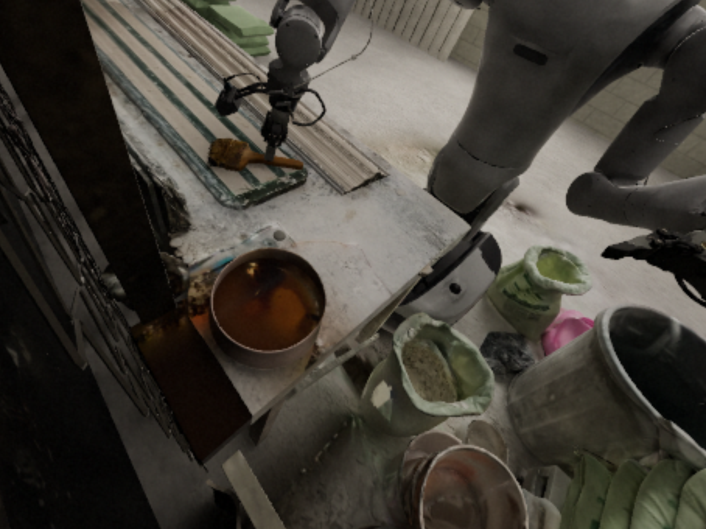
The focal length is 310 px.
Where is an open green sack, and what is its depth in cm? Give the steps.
Position in the image: (515, 283)
Endpoints: (507, 320), (570, 252)
Apparent size = √((570 − 507)² + (320 − 252)²) = 93 px
Real size ≈ 45.3 cm
Distance from the camera = focal length × real size ÷ apparent size = 310 × 45.3 ÷ 93 = 151.0 cm
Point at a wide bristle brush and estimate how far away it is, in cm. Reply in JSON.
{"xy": [230, 148], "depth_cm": 71.3}
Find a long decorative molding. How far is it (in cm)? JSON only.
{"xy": [213, 59], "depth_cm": 102.4}
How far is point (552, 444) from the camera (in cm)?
112.8
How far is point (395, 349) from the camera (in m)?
0.907
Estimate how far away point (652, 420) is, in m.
0.839
